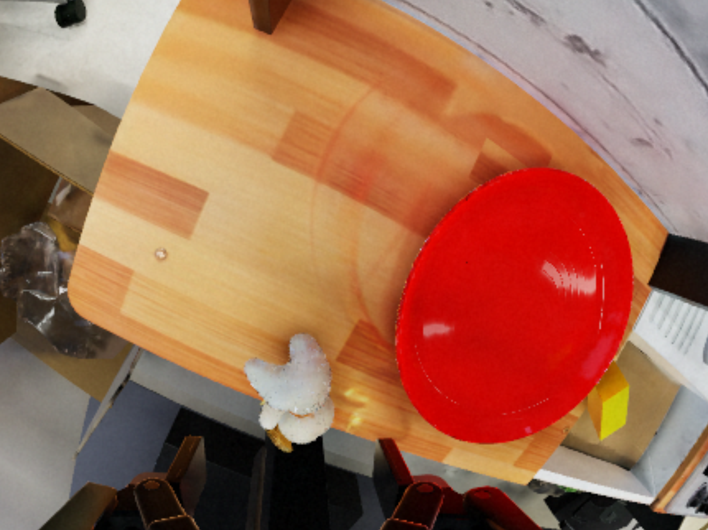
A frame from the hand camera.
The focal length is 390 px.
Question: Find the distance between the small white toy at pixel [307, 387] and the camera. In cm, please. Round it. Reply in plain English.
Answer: The distance from the camera to the small white toy at pixel [307, 387] is 19 cm.

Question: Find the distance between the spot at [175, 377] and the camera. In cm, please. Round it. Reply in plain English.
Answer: The distance from the camera to the spot at [175, 377] is 81 cm.

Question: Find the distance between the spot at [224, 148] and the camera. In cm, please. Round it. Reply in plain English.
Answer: The distance from the camera to the spot at [224, 148] is 20 cm.

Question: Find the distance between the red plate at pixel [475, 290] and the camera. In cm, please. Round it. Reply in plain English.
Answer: The distance from the camera to the red plate at pixel [475, 290] is 23 cm.

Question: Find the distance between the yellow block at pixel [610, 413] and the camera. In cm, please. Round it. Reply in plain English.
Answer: The distance from the camera to the yellow block at pixel [610, 413] is 24 cm.

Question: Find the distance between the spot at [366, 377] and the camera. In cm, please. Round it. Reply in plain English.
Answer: The distance from the camera to the spot at [366, 377] is 24 cm.

